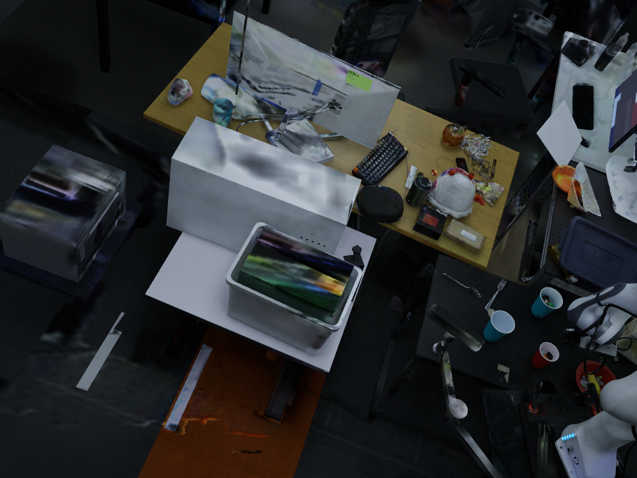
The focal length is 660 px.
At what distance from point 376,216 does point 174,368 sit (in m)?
1.16

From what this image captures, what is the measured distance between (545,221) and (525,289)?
141.5cm

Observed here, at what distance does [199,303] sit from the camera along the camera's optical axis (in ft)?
8.14

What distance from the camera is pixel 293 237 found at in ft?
7.89

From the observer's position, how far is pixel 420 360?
99.50 inches

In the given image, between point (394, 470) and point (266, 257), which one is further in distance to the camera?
point (394, 470)

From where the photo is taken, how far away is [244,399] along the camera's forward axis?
2.98 m

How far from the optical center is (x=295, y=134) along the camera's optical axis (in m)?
2.90

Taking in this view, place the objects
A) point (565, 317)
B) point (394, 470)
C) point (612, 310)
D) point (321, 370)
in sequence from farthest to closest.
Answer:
point (394, 470), point (565, 317), point (321, 370), point (612, 310)

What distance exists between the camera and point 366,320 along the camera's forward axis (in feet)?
11.03

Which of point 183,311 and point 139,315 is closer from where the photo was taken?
point 183,311

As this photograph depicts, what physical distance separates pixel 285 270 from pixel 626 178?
176.4 cm

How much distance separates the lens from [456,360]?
2491mm

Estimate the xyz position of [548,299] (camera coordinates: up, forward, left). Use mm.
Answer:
(-245, 2662, -931)

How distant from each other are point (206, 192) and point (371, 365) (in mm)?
1310

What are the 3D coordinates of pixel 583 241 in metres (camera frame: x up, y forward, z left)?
(-0.009, 2.771, -1.116)

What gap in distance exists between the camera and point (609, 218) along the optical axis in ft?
9.82
